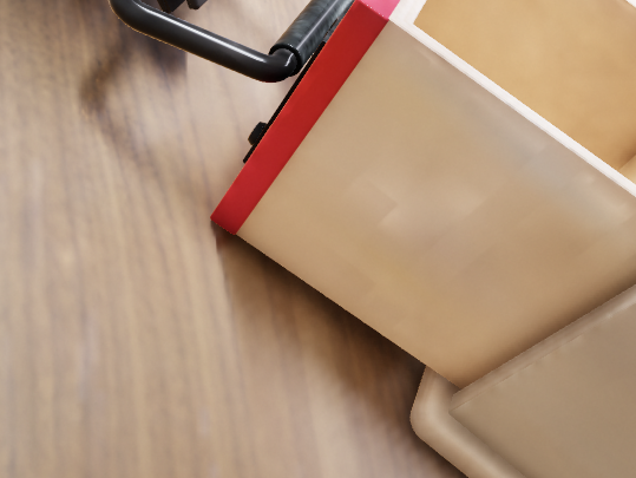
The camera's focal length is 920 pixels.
What's the camera depth reading for the spot at pixel [11, 410]? Give it in millimeters. 208
Quick one: depth of the spot at pixel [264, 213]? Give it in millimeters. 270
I'd like the distance from the camera to the spot at pixel [257, 413]. Give it in millimeters. 250
Checking: how far is the spot at pixel [466, 436] from my camera right now? Give it in millimeters. 279
Checking: how far is the spot at pixel [316, 260] from my camera right now? Give it in millimeters. 274
